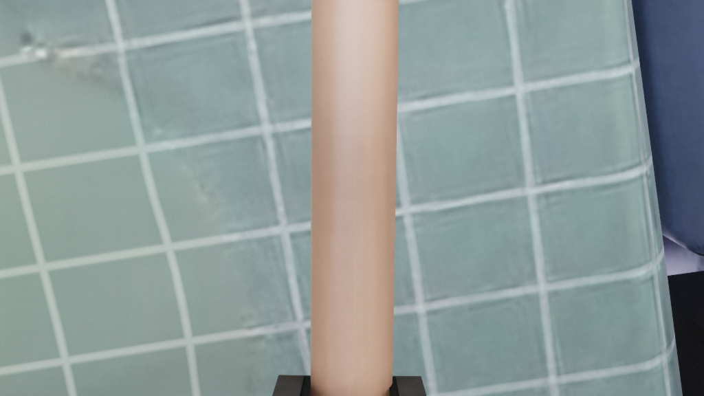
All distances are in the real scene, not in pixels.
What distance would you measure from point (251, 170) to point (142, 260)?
5.6 centimetres

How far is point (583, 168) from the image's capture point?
292 millimetres

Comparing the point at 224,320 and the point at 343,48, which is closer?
the point at 343,48

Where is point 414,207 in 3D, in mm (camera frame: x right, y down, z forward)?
(24, 4, 294)

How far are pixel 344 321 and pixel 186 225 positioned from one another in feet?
0.559

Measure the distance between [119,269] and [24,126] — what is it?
0.065 metres

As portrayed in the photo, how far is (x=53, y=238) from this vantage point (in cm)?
29.7

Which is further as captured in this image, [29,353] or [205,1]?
[29,353]

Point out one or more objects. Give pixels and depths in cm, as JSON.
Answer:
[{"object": "wooden drumstick", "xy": [339, 141], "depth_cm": 13.4}]

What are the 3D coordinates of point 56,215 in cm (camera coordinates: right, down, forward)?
(-11.4, 0.7, 29.5)

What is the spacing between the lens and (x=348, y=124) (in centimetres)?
13.3

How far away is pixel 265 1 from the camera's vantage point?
280mm

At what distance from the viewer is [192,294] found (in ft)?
0.987

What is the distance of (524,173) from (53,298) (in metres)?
0.190

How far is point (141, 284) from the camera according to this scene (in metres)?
0.300

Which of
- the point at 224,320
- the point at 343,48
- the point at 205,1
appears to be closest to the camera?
the point at 343,48

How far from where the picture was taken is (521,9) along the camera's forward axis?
0.281 metres

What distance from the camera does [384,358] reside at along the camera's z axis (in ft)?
0.464
